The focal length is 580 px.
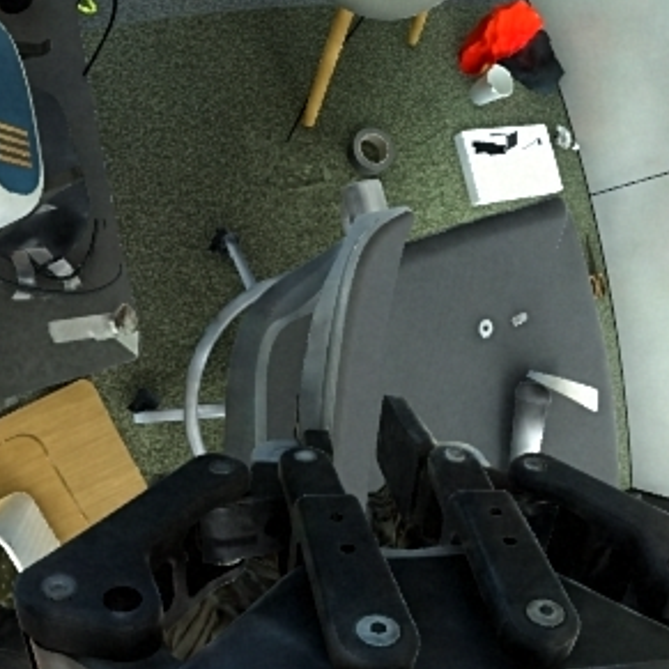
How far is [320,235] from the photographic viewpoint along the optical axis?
4.480 feet

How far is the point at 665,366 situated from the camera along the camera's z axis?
1537 mm

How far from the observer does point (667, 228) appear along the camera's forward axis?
1.420 metres

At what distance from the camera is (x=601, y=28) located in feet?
4.592

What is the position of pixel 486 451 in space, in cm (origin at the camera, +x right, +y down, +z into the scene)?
(17.8, 13.5, 64.8)

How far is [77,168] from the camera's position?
0.372 meters

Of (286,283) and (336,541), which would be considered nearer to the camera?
(336,541)

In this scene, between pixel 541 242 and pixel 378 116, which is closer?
pixel 541 242

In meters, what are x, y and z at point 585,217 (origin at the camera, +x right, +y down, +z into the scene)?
(0.788, -0.353, 1.664)

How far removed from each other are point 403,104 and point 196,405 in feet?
3.157

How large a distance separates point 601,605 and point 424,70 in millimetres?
1603

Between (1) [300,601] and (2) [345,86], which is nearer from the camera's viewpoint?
(1) [300,601]

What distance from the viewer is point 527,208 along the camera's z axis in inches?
25.70

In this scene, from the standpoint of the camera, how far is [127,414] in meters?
1.212

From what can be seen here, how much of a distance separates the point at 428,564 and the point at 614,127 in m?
1.738

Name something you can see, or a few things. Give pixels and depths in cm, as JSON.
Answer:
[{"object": "red-orange cloth", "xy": [488, 49], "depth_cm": 142.2}]

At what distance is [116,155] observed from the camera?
3.930ft

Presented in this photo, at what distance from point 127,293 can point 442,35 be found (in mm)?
1384
